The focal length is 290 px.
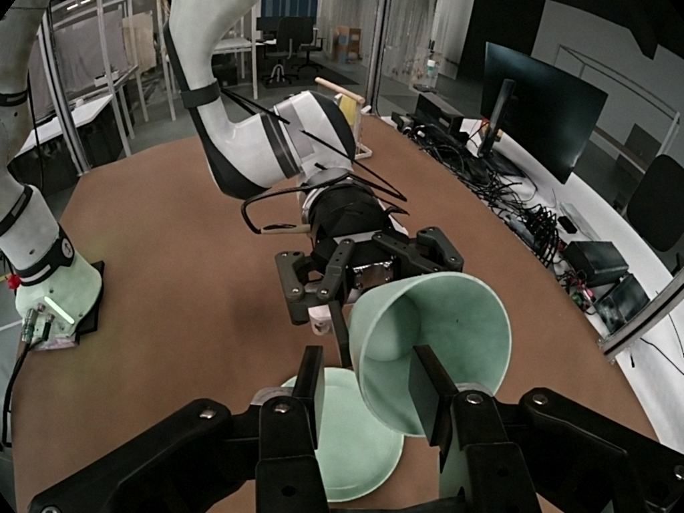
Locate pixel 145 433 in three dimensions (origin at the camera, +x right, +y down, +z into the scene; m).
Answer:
(-0.045, 0.040, 0.046)

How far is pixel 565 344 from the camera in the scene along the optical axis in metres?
0.435

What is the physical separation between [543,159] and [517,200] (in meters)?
0.186

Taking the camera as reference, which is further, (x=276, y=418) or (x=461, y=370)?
(x=461, y=370)

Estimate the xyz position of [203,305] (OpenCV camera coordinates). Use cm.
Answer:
(-23.1, 8.2, 43.5)

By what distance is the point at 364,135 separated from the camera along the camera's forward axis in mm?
928

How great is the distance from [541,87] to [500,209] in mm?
493

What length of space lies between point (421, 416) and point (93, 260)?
26.98 inches

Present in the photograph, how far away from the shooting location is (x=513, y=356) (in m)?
0.418

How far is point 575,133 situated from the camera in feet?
1.930

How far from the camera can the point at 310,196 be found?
289 mm

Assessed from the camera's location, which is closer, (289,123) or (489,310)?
(489,310)

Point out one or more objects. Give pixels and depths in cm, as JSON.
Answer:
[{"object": "cup rack", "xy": [344, 91], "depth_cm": 69.1}, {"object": "screen", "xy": [550, 116], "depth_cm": 67.7}, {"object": "pale grey slab", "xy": [571, 209], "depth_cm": 79.5}]

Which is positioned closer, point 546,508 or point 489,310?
point 489,310

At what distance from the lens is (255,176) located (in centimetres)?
31.8

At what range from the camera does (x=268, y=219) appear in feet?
1.937

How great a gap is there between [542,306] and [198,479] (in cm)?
64.0

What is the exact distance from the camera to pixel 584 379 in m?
0.380
